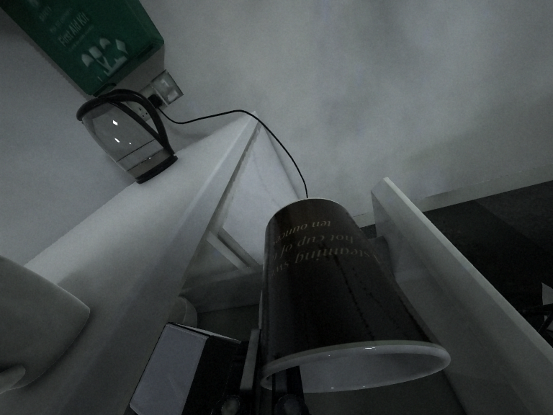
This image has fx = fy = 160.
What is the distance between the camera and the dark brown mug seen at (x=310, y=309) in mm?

~70 mm

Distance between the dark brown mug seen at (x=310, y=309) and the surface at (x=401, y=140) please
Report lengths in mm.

~927 mm

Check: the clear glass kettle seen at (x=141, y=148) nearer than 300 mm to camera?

nope

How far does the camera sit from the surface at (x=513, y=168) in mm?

~801 mm

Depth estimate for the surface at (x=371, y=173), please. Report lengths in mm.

~847 mm

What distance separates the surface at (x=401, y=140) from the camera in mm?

~734 mm

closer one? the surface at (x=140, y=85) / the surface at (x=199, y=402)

the surface at (x=199, y=402)

